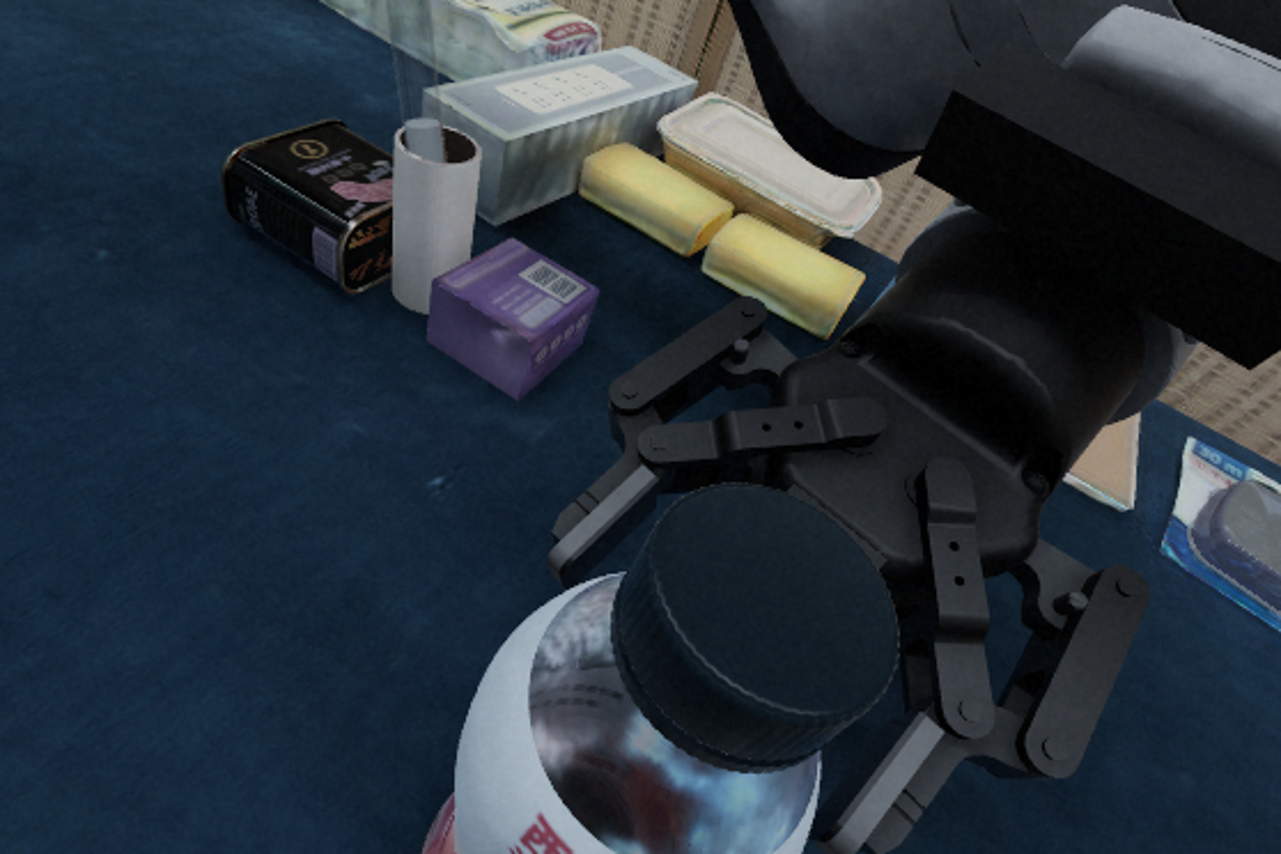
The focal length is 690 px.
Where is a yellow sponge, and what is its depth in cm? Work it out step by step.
Position in the image: (790, 267)
Edges: (714, 236), (844, 310)
Apparent span = √((844 - 714)² + (310 - 236)²) = 150 px
Physical span ≈ 10.8 cm
Distance = focal length · physical span / apparent span = 690 · 10.8 / 150 = 49.7 cm
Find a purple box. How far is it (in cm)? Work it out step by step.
Position in the image: (480, 324)
Edges: (445, 272), (571, 353)
Apparent span = √((571 - 445)² + (353 - 272)²) = 150 px
Physical span ≈ 8.7 cm
Distance = focal length · physical span / apparent span = 690 · 8.7 / 150 = 40.0 cm
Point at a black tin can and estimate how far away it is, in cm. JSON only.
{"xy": [343, 233], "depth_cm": 37.9}
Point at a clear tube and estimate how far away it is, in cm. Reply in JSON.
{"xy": [405, 33], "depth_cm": 32.9}
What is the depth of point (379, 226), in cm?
40.1
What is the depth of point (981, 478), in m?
0.192
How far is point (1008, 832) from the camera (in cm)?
29.7
